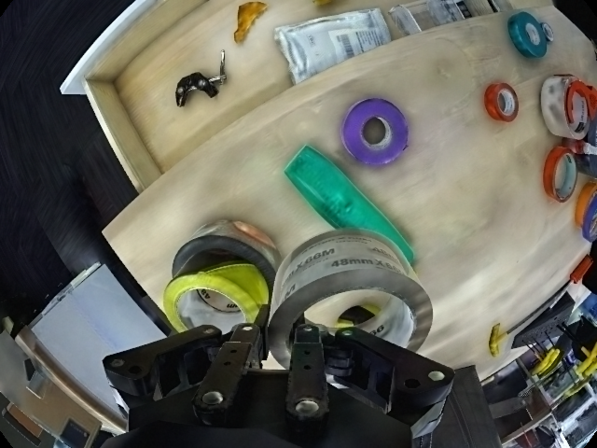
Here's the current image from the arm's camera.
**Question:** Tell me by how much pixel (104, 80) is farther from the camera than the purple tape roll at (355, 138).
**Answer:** 3.5 inches

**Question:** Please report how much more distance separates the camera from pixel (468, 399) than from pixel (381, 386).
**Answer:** 10.1 inches

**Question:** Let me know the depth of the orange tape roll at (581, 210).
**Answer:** 10.2 inches

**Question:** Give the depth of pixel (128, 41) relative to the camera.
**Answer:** 11.0 inches

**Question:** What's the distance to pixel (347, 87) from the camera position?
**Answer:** 9.5 inches

